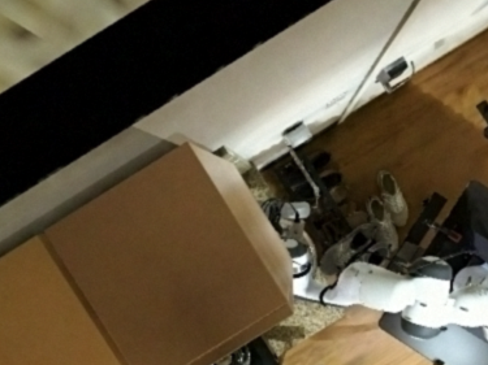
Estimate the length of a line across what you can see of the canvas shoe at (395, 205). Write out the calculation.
Physical size: about 27.4 cm
Opposite edges: (383, 170), (402, 225)
Apparent size = sqrt((402 - 383)^2 + (225 - 170)^2) = 58 px
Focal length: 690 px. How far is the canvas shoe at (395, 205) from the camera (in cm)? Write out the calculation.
Distance = focal length * physical size / apparent size = 690 * 27.4 / 58 = 326.0 cm
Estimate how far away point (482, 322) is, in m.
1.812
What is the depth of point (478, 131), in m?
3.255
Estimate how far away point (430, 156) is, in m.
3.255
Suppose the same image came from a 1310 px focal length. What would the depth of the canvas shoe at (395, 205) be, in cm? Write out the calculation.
Distance = focal length * physical size / apparent size = 1310 * 27.4 / 58 = 618.9 cm
